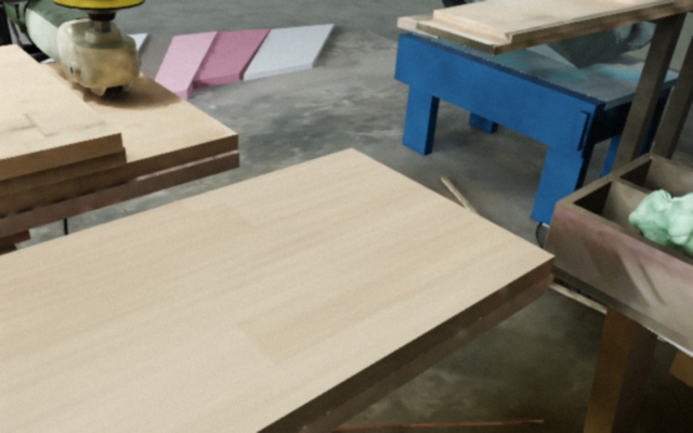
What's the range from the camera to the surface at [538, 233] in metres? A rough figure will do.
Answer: 2.3
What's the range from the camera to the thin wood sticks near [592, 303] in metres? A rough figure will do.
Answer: 1.9
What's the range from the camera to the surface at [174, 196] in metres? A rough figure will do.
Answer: 2.4
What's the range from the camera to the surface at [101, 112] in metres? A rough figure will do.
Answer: 0.7
